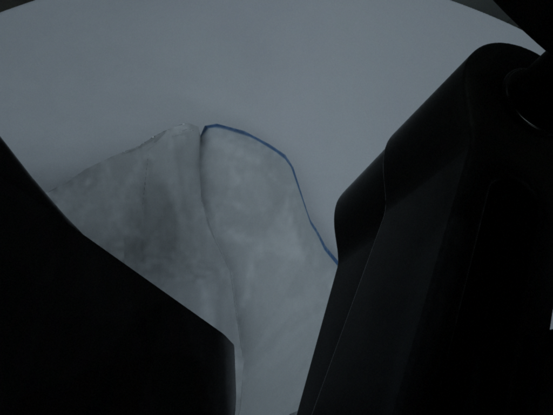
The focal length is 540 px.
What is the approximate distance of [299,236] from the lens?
29.1cm

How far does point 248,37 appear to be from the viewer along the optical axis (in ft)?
1.30

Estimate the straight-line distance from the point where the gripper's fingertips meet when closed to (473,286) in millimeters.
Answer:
26

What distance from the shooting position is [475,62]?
3.23 inches

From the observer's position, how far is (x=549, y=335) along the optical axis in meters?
0.07

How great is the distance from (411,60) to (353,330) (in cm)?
39.8

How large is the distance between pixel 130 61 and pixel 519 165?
0.32 metres

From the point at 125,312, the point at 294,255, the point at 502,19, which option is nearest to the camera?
the point at 125,312

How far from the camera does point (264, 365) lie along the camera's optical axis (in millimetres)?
265

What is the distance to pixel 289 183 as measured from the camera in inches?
11.79

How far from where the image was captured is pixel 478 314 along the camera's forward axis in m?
0.07

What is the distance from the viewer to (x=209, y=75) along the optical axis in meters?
0.37

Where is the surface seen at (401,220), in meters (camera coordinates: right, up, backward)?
(0.020, -0.002, -0.085)

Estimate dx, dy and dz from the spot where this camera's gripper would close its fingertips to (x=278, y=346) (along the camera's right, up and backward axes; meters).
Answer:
(-0.011, -0.042, -0.180)

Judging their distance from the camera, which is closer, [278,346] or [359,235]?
[359,235]

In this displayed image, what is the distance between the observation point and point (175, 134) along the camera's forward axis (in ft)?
0.86

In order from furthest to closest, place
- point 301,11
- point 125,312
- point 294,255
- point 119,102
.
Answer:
point 301,11 > point 119,102 > point 294,255 > point 125,312

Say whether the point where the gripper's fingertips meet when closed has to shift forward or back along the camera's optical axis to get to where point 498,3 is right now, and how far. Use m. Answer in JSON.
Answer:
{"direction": "back", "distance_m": 0.019}

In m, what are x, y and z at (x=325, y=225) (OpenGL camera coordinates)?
(0.032, -0.011, -0.351)

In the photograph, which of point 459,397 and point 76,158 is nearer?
point 459,397

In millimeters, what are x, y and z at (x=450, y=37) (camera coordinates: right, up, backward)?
(150, 146, -467)

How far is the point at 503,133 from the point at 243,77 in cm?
31.7

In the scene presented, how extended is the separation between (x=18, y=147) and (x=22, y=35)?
80 millimetres

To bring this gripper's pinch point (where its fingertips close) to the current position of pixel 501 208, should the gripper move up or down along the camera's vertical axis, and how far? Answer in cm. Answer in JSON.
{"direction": "up", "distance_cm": 2.7}

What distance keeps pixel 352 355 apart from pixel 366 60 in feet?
1.24

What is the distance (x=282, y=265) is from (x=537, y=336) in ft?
0.71
